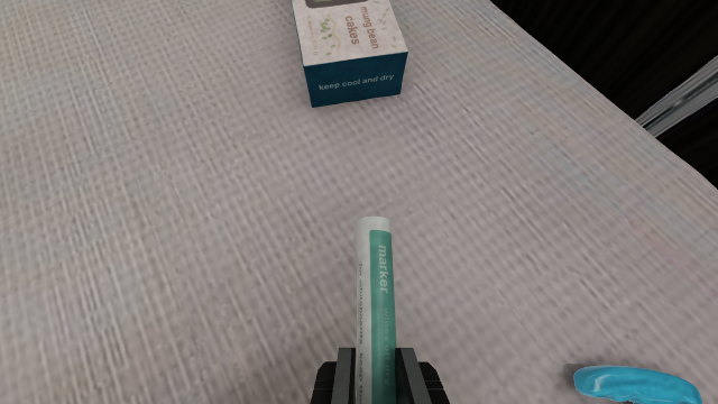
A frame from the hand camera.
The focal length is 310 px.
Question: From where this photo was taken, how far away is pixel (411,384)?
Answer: 0.098 meters.

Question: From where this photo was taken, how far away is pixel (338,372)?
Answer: 0.104 meters.

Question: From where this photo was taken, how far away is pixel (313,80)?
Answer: 0.277 meters.

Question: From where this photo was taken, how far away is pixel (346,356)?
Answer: 0.113 meters.

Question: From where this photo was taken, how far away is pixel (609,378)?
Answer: 0.192 meters.

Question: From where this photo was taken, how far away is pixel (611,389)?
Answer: 0.190 meters.

